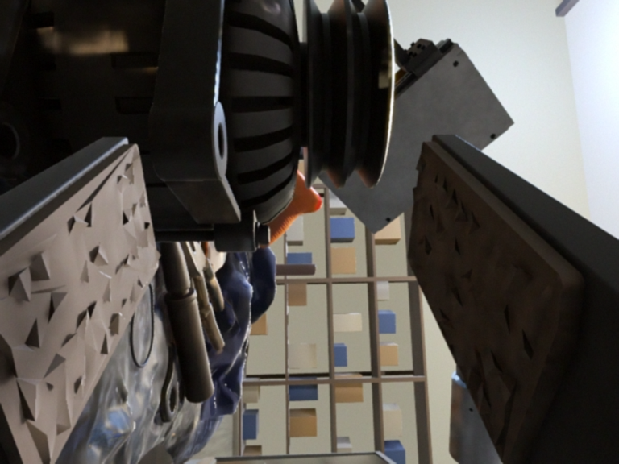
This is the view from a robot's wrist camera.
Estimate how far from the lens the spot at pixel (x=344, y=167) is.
About 0.194 m

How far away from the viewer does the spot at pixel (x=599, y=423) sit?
About 0.035 m

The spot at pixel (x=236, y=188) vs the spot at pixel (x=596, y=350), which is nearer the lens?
The spot at pixel (x=596, y=350)

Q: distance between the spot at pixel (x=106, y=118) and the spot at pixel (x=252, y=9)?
About 0.065 m

